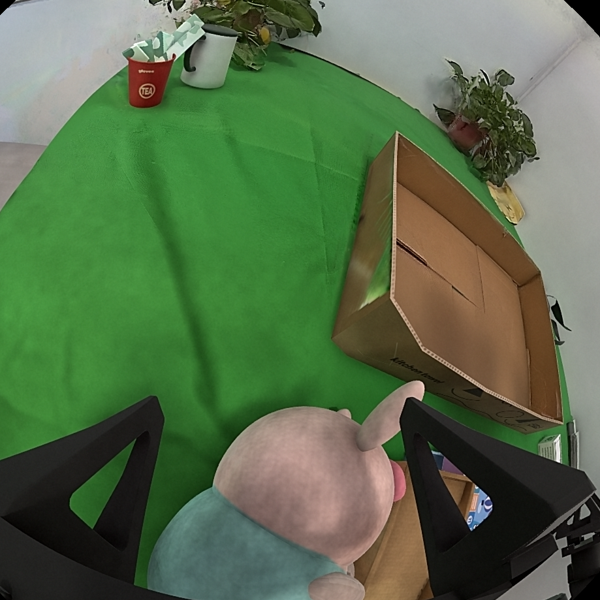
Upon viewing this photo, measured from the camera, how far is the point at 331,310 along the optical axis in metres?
0.27

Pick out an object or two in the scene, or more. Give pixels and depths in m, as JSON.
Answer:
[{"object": "red cup", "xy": [145, 92], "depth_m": 0.276}, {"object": "green potted plant", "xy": [283, 12], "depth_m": 0.410}, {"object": "white lidded mug", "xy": [208, 70], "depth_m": 0.343}, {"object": "large brown cardboard box", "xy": [468, 350], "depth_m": 0.336}]

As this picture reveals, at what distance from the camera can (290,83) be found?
1.659 ft

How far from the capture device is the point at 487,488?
49 mm

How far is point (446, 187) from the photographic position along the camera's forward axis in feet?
1.38

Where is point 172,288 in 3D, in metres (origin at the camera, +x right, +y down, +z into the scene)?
(-0.106, -0.010, 0.216)

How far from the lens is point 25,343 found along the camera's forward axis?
143 millimetres

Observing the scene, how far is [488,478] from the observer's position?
4.9 cm

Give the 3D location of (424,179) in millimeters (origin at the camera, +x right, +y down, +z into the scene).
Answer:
(214, -207, 423)

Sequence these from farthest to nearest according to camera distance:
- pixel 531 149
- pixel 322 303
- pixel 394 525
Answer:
pixel 531 149 → pixel 322 303 → pixel 394 525

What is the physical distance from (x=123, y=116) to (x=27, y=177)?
160 mm

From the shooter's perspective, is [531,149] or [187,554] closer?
[187,554]

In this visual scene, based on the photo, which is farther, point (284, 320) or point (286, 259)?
point (286, 259)

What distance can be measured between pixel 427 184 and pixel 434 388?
34.5 centimetres

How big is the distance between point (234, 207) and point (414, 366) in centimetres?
23.5

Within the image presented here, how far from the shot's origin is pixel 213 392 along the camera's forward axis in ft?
0.64

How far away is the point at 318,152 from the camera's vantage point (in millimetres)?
394

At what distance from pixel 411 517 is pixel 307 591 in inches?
4.20
